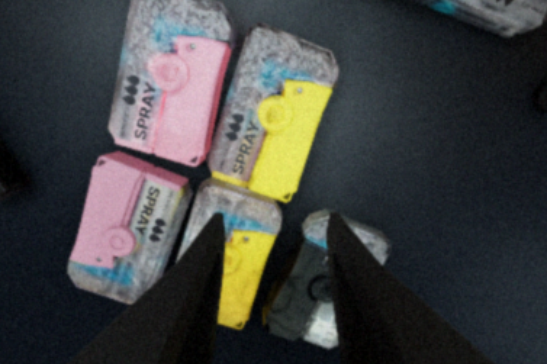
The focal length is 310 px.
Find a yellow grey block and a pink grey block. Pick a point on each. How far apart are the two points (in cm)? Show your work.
Yellow grey block: pixel (270, 147), depth ≈ 18.1 cm
Pink grey block: pixel (155, 80), depth ≈ 17.0 cm
Gap in the image plane ≈ 7.2 cm
Depth gap = 18.1 - 17.0 = 1.1 cm
Total distance = √(gap in the image plane² + depth gap²) = √(7.2² + 1.1²) = 7.3 cm
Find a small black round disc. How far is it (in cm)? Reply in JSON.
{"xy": [541, 99], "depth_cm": 19.7}
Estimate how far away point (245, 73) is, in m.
0.17
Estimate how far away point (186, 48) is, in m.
0.17
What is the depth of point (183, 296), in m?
0.07
